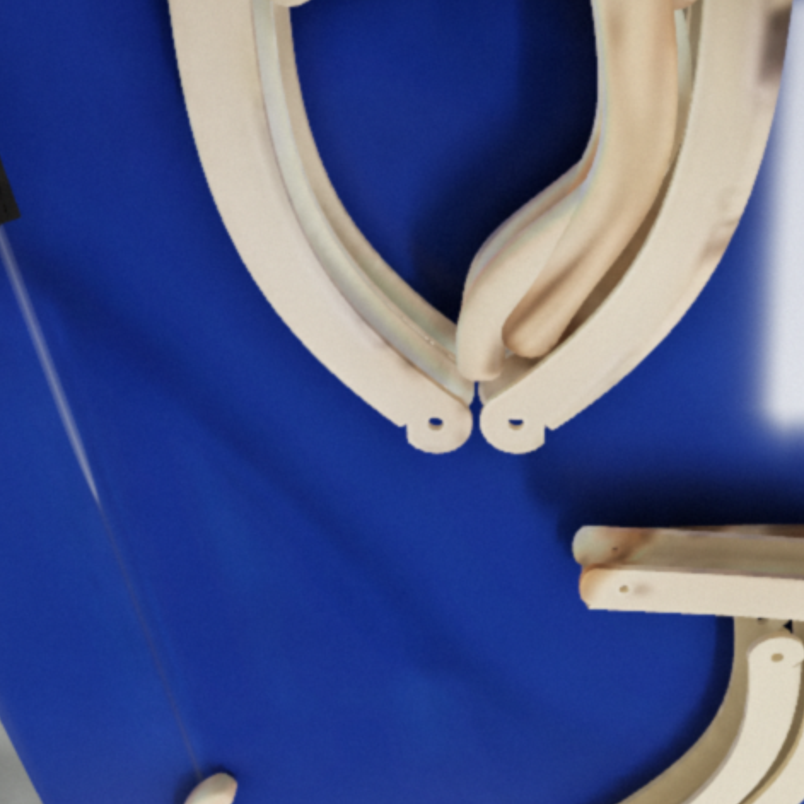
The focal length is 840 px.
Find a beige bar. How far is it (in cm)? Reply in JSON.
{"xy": [728, 577], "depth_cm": 13.3}
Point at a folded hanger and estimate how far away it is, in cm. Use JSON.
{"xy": [681, 209], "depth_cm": 10.4}
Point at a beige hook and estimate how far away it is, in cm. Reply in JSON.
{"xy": [210, 794], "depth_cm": 18.0}
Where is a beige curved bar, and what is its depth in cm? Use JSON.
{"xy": [733, 757], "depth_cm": 16.6}
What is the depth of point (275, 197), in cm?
10.5
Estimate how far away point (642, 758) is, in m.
0.182
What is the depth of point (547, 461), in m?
0.147
